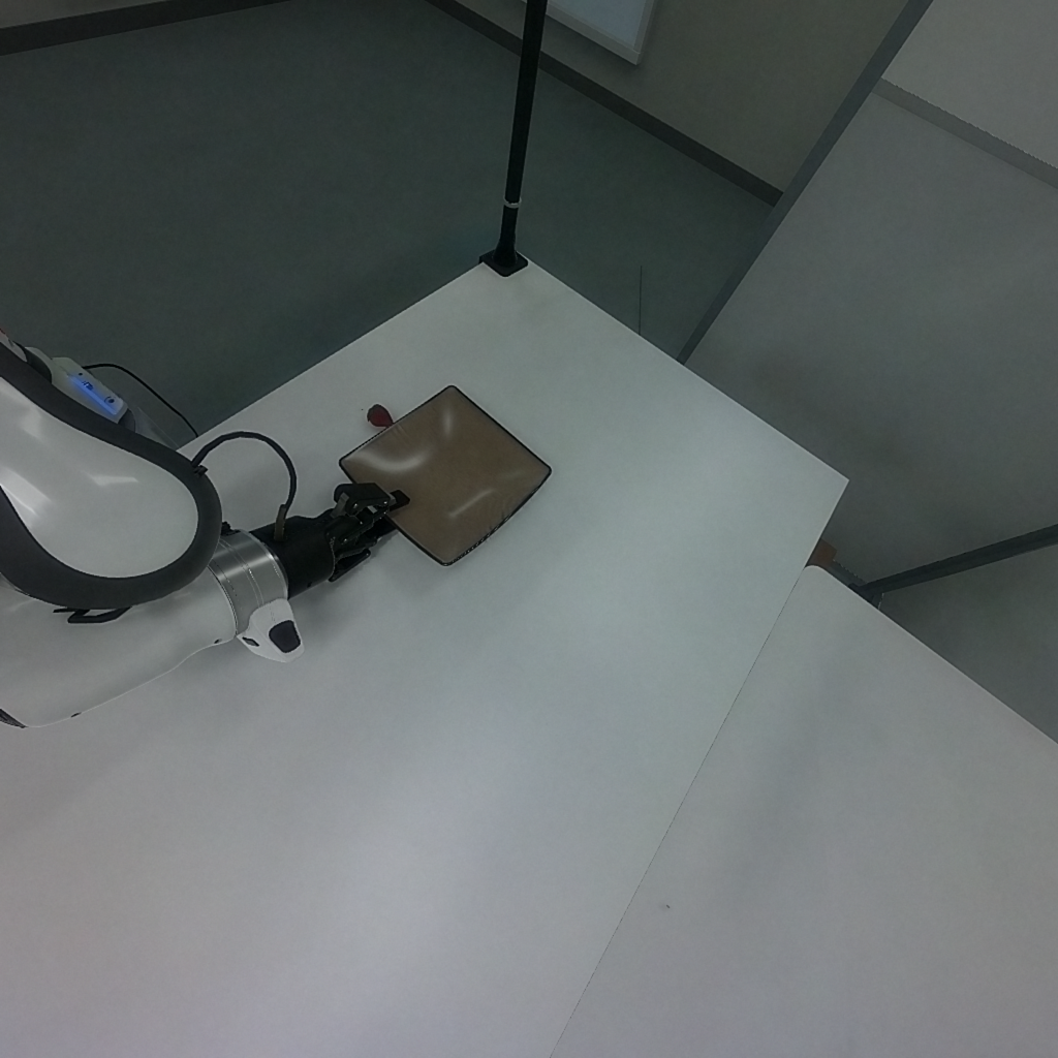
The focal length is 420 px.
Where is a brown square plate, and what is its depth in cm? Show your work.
Pixel: (437, 443)
Edges: (396, 421), (501, 525)
Span in pixels = √((501 - 396)² + (525 - 421)²) = 148 px
Physical span ≈ 21.3 cm
Depth = focal length × physical span / span in pixels = 420 × 21.3 / 148 = 60.4 cm
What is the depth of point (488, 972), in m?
0.42
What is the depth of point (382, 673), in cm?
51.2
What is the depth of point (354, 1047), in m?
0.38
